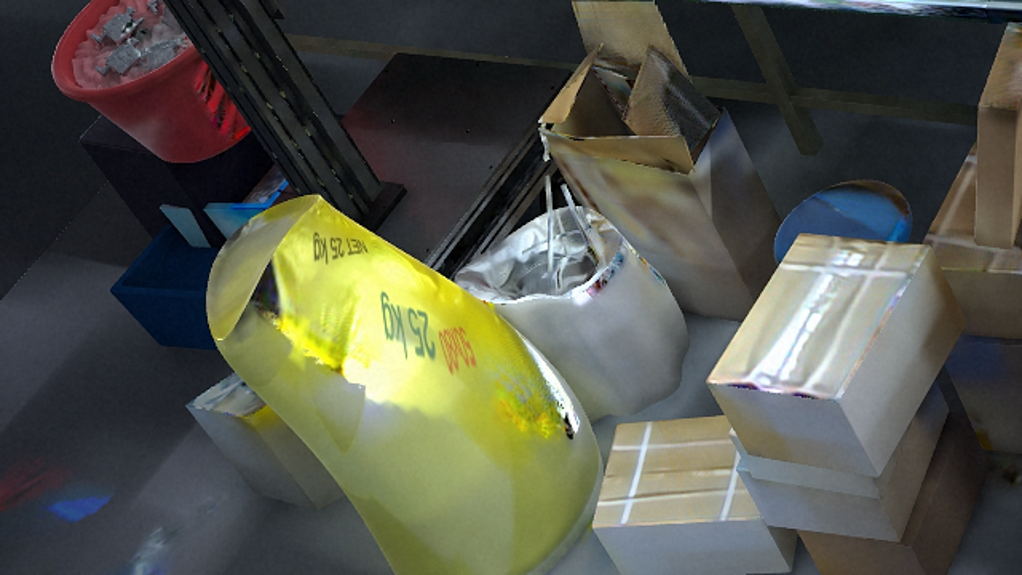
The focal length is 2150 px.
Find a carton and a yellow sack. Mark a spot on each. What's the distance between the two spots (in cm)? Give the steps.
Carton: pixel (923, 545), depth: about 363.0 cm
Yellow sack: pixel (431, 452), depth: about 397.9 cm
Difference in the image plane: about 85.4 cm
Depth difference = 397.9 - 363.0 = 34.9 cm
Straight-line distance = sqrt(difference in the image plane^2 + depth difference^2) = sqrt(85.4^2 + 34.9^2) = 92.3 cm
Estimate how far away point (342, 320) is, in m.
3.943
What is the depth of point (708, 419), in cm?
399.1
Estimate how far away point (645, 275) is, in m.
4.196
